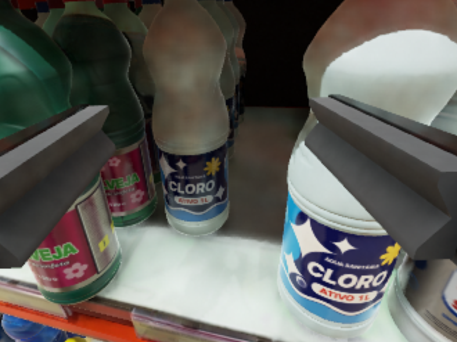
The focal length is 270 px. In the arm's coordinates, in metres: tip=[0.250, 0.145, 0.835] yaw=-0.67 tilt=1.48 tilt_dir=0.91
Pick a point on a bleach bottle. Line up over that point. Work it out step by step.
Bleach bottle: pixel (175, 46)
Going straight down, the gripper lands: below the image
Gap right in the image ≈ -0.024 m
Gap up in the image ≈ 0.106 m
Image right, in the arm's axes = (cos(yaw), sin(yaw)) = (cos(-0.67), sin(-0.67)) = (0.784, -0.621)
Image up, in the arm's axes = (-sin(yaw), cos(yaw)) = (0.621, 0.784)
Move = gap right × image right + gap up × image up = -0.024 × (0.784, -0.621) + 0.106 × (0.621, 0.784) = (0.047, 0.098) m
New position = tip + move = (0.250, 0.145) + (0.047, 0.098) = (0.297, 0.243) m
Distance to move = √(0.047² + 0.098²) = 0.109 m
Lined up before the move (within 0.02 m)? 0.109 ≥ 0.02, so no
